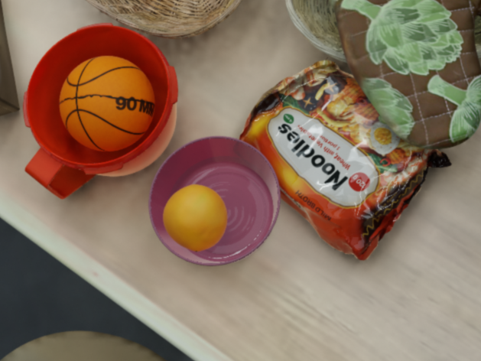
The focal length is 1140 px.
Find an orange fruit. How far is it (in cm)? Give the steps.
Location: (199, 206)
Opposite edges: (173, 194), (219, 240)
Size in the image = √((219 − 173)² + (240 − 194)²) = 65 px
Real size ≈ 5.8 cm
Depth = focal length × real size ÷ size in the image = 1140 × 5.8 ÷ 65 = 101.7 cm
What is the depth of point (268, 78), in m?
1.084
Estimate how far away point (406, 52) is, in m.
0.967
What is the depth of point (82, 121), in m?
1.033
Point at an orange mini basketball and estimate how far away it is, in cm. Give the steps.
Location: (116, 120)
Opposite edges: (73, 70), (140, 137)
Size in the image = √((140 − 73)² + (137 − 70)²) = 95 px
Real size ≈ 8.8 cm
Depth = focal length × real size ÷ size in the image = 1140 × 8.8 ÷ 95 = 105.6 cm
